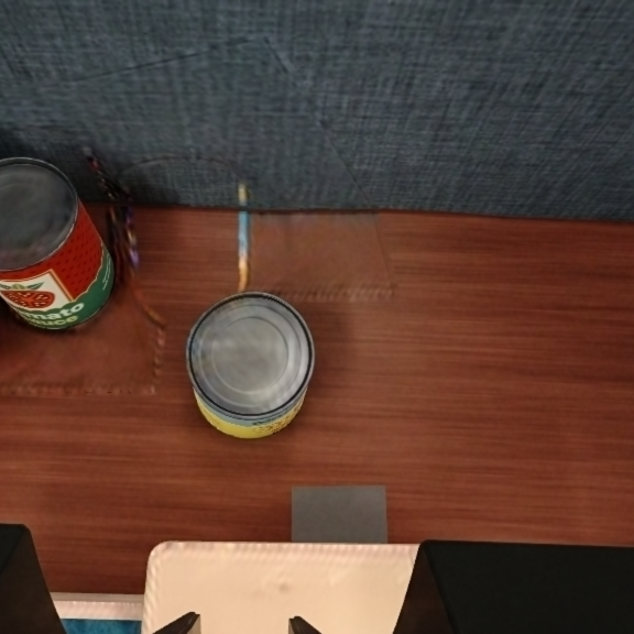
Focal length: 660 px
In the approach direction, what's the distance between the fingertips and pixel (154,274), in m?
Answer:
0.263 m
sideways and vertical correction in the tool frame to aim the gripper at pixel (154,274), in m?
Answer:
0.065 m left, 0.018 m down
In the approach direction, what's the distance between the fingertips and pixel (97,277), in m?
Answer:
0.232 m
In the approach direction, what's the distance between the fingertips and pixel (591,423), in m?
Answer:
0.206 m
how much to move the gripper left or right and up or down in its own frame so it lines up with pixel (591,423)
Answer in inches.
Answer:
7.2 in right, 3.2 in down
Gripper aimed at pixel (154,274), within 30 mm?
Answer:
nope
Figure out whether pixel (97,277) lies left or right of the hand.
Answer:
left
